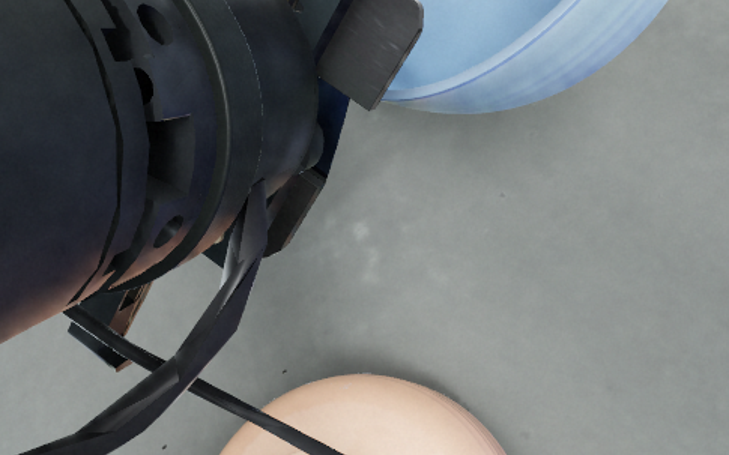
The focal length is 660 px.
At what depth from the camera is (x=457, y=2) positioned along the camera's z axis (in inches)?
10.54

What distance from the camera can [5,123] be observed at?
0.204 ft

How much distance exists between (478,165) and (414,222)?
48 mm

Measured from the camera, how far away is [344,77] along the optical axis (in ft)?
0.51

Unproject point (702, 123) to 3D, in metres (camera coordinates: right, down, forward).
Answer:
(0.173, -0.053, 0.332)

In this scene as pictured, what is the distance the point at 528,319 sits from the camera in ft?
1.03

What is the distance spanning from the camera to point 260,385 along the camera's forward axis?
33.7 cm

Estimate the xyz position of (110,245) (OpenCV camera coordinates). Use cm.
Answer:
(-3.2, 0.2, 8.3)

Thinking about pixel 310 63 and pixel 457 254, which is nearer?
pixel 310 63

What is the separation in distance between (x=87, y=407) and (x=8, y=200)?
1.088ft

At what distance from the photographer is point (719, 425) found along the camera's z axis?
27.3cm

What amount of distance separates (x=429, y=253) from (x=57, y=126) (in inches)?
11.15

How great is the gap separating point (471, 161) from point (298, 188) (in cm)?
20.7

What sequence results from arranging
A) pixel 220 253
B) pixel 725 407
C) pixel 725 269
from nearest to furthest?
pixel 220 253 < pixel 725 407 < pixel 725 269

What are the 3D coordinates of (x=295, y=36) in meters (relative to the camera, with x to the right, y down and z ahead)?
(-0.014, -0.038, 0.128)

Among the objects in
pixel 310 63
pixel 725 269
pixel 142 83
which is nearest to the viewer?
pixel 142 83

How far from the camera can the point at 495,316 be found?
31.9 cm

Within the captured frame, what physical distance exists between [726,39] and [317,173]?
0.939ft

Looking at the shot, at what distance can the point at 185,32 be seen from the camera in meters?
0.09

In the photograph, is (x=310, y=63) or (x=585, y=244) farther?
(x=585, y=244)

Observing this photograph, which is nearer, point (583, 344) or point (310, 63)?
point (310, 63)

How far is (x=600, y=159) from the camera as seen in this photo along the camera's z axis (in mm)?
339

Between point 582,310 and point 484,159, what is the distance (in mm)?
98
